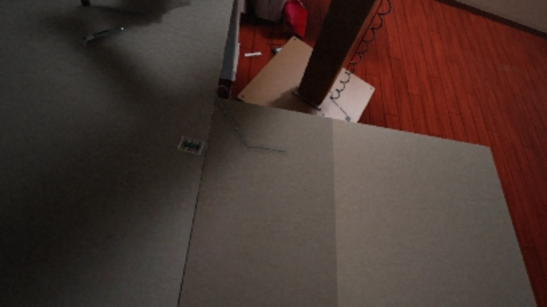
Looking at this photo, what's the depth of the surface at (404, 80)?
2.017 m

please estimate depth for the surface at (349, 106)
1.478 m

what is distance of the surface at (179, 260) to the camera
0.702 m

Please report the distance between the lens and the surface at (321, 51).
1.168 m

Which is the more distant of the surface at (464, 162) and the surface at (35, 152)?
the surface at (464, 162)

